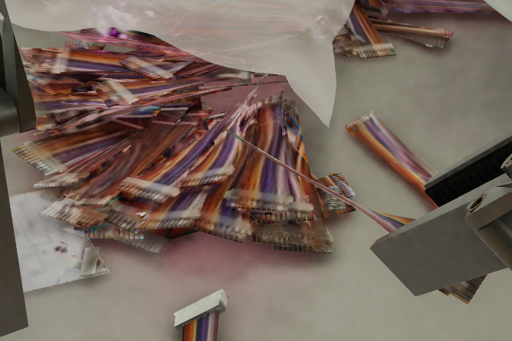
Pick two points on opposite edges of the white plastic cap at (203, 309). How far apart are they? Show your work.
Physical size ≈ 2.3 cm
Edges: (174, 325), (229, 297)
Size in the image = √((229 - 174)² + (325 - 297)²) = 62 px
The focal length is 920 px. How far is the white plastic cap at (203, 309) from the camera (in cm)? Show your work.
Depth = focal length · physical size / size in the image = 920 · 2.3 / 62 = 34.1 cm
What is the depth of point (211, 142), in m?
0.427
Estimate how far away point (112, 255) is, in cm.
38.8
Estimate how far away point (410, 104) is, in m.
0.523
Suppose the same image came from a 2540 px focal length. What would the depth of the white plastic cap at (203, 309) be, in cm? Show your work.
Depth = focal length · physical size / size in the image = 2540 · 2.3 / 62 = 94.2 cm
